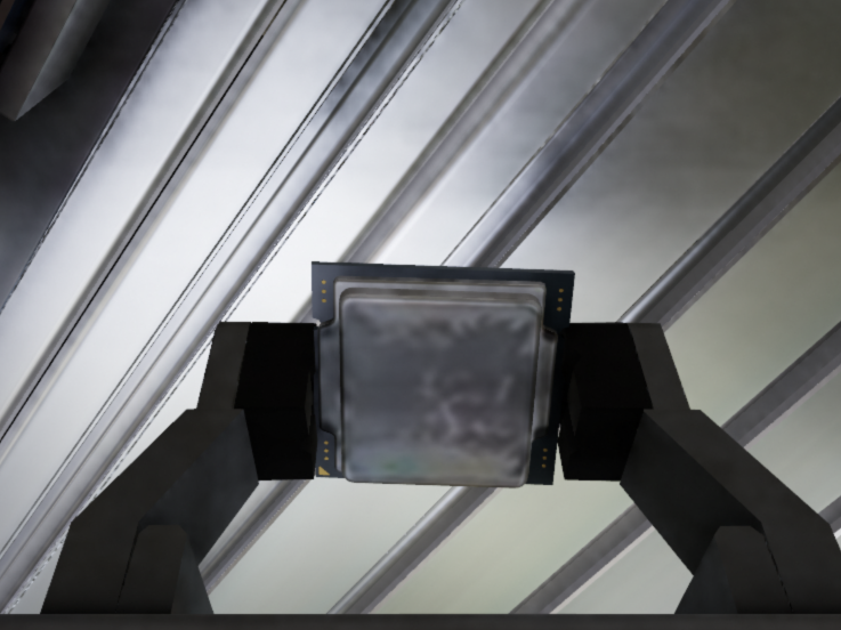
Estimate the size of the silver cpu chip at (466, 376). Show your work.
True size ≈ 3.7 cm
Edge pixels: (316, 371), (563, 380)
Size in the image = √((563 - 316)² + (380 - 371)²) = 247 px
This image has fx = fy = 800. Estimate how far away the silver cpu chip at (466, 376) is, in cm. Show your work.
Depth = focal length × true size / size in the image = 800 × 3.7 / 247 = 12.0 cm
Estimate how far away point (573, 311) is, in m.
0.171
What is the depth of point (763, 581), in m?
0.086
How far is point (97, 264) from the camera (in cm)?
16.6
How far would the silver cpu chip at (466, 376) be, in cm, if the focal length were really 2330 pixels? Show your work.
Depth = focal length × true size / size in the image = 2330 × 3.7 / 247 = 34.9 cm
